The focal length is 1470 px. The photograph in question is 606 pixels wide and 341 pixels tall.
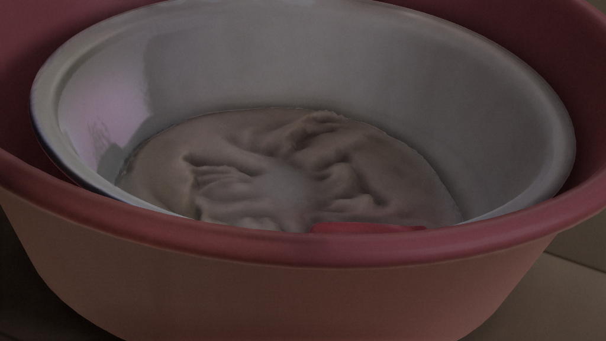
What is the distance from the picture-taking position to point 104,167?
1053mm

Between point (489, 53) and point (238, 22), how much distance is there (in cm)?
19.8

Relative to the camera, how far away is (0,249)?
1.026 metres

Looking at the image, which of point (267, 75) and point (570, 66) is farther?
point (267, 75)

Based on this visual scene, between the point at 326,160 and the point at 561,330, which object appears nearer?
the point at 561,330

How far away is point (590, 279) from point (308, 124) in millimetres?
246

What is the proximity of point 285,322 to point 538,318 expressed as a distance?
0.231 m

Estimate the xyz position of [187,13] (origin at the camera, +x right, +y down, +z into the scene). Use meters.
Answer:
(-0.088, -0.120, 1.129)

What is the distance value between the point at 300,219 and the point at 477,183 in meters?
0.139

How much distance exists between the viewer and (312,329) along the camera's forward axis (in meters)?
0.865

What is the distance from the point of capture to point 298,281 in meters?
0.823

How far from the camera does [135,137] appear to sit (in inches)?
43.19

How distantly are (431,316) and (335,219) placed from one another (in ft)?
0.560

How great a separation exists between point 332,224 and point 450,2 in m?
0.238

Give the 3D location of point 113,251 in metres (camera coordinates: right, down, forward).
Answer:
(-0.108, 0.046, 0.840)

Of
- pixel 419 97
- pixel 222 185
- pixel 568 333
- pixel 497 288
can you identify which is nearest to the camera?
pixel 497 288

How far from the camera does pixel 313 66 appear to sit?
1.162m

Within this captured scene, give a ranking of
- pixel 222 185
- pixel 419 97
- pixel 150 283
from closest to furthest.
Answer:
pixel 150 283, pixel 222 185, pixel 419 97

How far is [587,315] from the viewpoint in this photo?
102.0 cm

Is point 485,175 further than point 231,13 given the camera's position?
No

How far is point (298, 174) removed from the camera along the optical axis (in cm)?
108.5

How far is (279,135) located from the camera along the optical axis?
1122 mm

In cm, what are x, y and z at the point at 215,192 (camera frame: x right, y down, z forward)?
(-6.3, 1.5, 105.7)
